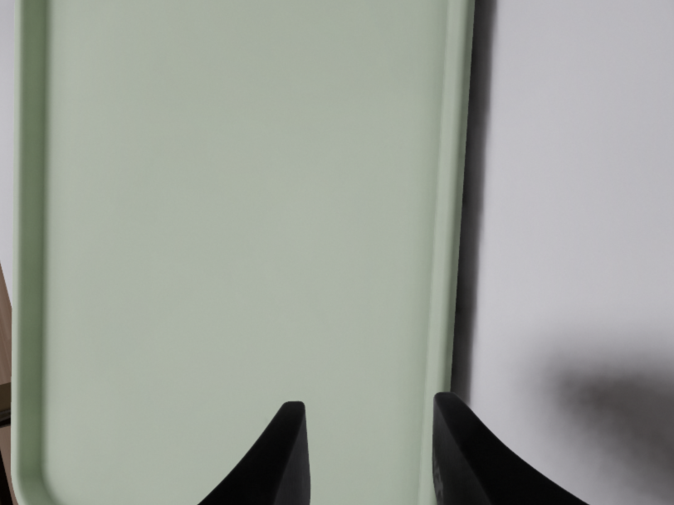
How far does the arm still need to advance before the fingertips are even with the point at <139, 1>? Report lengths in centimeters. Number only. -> 19.9
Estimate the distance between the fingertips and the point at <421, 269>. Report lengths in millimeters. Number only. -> 96
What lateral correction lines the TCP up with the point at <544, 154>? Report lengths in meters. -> right 0.066
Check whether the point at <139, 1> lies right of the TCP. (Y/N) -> N
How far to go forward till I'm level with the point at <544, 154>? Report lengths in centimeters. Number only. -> 8.6
